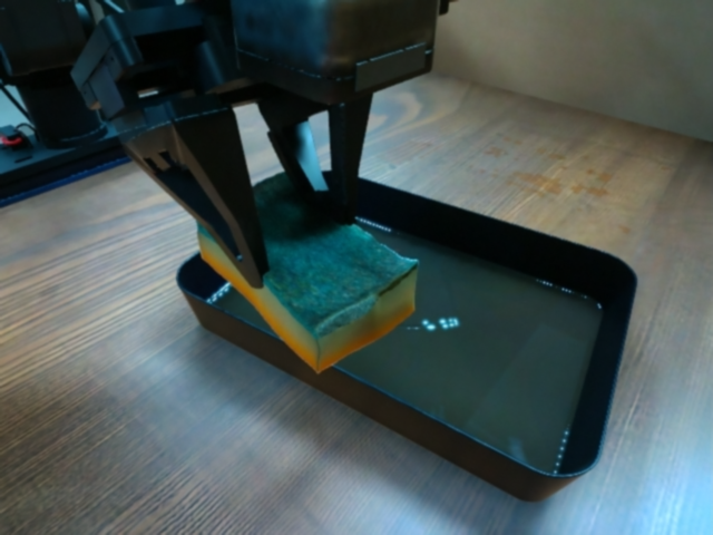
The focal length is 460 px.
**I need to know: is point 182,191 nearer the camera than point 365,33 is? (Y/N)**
N.

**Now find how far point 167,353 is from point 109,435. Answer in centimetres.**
6.1

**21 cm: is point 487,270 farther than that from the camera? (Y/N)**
Y.

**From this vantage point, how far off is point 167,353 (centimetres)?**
30.7

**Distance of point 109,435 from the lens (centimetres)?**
26.1

